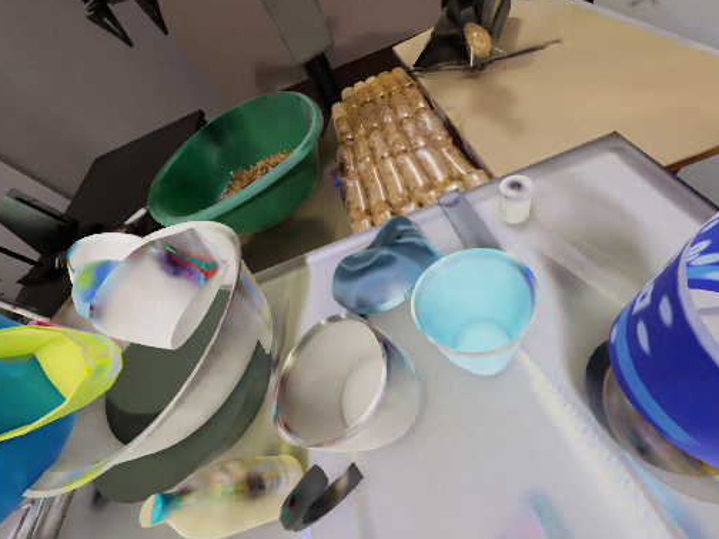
what is distance of the crumpled blue cloth seen at <397, 260> to the camera
In inches, please.
Approx. 12.6 in
What depth does the camera see the large green basin seen at <181, 183> at, in inches?
Approx. 35.3 in
Between the spot at pixel <355, 270> and the light blue plastic cup seen at <480, 331>, which is further from where the shot was taken?
The spot at pixel <355, 270>
Work out how far the spot at pixel <335, 109> is from the spot at pixel <261, 110>. In inches, please.
Approx. 9.3 in
Quick one: the spot at pixel <261, 110> nearer the lens than the steel mug seen at <337, 397>? Yes or no?
No
Estimate the camera's range to the spot at pixel <335, 109>. In inches, please.
Approx. 37.8 in
Determine whether the spot at pixel <505, 245> is positioned farther from the camera than the spot at pixel <331, 101>. Yes or no?
No
